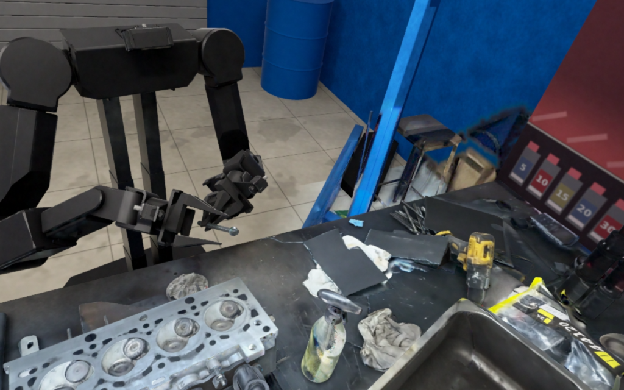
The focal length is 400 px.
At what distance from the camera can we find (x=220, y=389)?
65.4 cm

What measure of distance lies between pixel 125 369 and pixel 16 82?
0.563m

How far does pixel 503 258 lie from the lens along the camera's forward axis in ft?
4.019

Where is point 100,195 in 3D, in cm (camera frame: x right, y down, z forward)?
(-38.4, 0.2, 71.8)

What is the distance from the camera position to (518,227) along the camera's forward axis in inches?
53.72

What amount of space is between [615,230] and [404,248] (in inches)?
20.56

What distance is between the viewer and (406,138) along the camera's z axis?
2168mm

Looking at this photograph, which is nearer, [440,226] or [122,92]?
[122,92]

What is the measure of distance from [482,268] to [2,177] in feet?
3.572

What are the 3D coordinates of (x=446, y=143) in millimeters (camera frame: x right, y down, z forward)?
(726, -277, 2129)

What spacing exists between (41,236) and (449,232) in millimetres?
1020

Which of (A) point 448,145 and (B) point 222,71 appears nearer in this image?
(B) point 222,71

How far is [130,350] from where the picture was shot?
65.6 cm

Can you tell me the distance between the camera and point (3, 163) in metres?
0.774

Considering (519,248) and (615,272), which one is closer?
(615,272)

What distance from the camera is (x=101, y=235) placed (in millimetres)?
2176

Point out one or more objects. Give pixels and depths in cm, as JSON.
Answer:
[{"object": "dark grey sandpaper sheet", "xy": [364, 273], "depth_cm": 104.3}, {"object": "white cloth", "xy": [373, 252], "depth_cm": 110.4}]

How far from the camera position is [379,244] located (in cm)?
116.8
